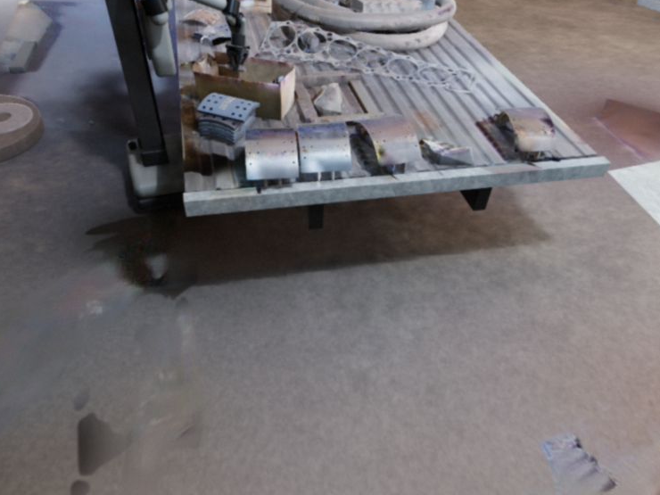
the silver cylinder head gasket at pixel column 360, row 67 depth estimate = 2.62 metres.
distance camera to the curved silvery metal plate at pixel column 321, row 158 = 1.85 metres.
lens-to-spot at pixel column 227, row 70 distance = 2.32 metres.
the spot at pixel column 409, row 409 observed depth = 1.91 metres.
